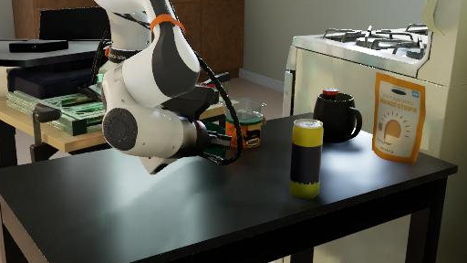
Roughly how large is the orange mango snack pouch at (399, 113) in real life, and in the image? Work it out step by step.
Physical span ≈ 18.7 cm
Opposite edges: (397, 162), (401, 79)
Apparent span = √((401 - 397)² + (162 - 79)²) = 83 px
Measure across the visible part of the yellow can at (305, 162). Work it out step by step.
Physical span ≈ 15.3 cm
Opposite edges: (303, 198), (308, 118)
Apparent span = √((308 - 303)² + (198 - 118)²) = 80 px
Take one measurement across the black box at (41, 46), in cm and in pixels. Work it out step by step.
Physical span ≈ 17.3 cm
Opposite edges: (9, 46), (68, 46)
Apparent span = 68 - 9 = 59 px
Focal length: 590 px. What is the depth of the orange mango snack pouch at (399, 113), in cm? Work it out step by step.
Depth = focal length · physical span / apparent span = 590 · 18.7 / 83 = 132.9 cm
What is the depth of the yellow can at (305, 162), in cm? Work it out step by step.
Depth = focal length · physical span / apparent span = 590 · 15.3 / 80 = 112.8 cm
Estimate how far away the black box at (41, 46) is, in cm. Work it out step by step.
Depth = focal length · physical span / apparent span = 590 · 17.3 / 59 = 173.0 cm
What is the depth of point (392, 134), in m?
1.34
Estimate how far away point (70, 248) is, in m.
0.94
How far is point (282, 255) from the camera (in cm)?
110.8
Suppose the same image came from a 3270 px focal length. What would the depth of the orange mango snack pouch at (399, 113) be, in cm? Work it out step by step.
Depth = focal length · physical span / apparent span = 3270 · 18.7 / 83 = 736.7 cm
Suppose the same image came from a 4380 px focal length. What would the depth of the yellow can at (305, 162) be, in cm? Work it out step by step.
Depth = focal length · physical span / apparent span = 4380 · 15.3 / 80 = 837.7 cm
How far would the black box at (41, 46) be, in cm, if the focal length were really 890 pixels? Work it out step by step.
Depth = focal length · physical span / apparent span = 890 · 17.3 / 59 = 261.0 cm
